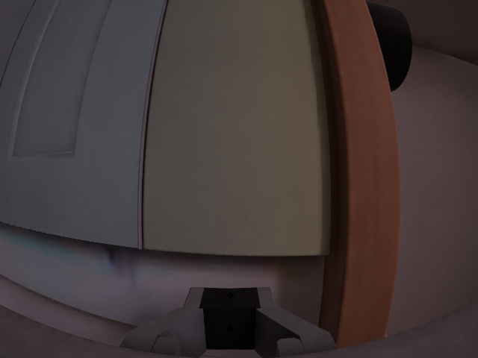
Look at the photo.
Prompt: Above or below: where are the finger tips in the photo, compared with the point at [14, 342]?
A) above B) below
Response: A

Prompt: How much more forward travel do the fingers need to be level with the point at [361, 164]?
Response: 0.6 inches

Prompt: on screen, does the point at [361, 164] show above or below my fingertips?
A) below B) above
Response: B

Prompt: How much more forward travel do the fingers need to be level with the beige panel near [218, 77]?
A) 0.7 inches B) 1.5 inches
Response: B

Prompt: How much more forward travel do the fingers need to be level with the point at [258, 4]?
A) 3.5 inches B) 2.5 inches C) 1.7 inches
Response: C

